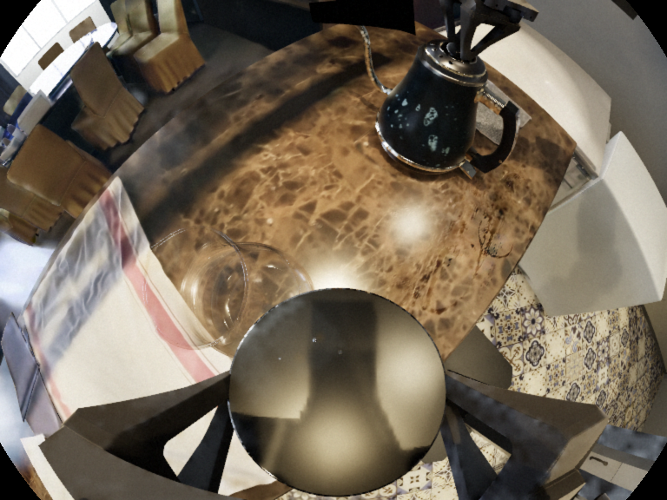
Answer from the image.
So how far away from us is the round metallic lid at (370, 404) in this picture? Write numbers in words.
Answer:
nine centimetres
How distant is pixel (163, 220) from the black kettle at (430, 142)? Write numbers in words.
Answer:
forty-two centimetres
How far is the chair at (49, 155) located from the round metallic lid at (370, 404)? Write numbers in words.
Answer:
two hundred centimetres
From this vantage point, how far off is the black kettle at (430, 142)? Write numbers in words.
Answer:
thirty-one centimetres
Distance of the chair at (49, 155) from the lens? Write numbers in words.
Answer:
eighty-six centimetres
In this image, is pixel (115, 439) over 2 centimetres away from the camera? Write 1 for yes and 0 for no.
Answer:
1
